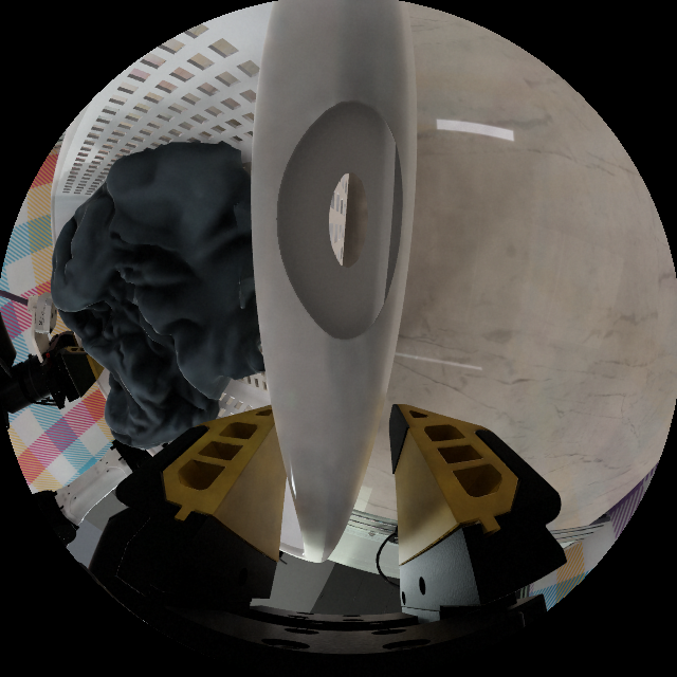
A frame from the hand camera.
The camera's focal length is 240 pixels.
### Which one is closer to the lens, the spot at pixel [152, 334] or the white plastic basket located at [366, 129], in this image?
the white plastic basket located at [366, 129]

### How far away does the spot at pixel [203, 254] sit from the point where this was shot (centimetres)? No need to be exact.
11 cm

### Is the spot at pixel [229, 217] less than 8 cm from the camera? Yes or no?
no

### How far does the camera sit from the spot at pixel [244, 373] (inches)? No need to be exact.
5 in

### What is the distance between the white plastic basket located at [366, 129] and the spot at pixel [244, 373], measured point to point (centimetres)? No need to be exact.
14 cm

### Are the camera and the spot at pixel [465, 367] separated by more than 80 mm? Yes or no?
yes

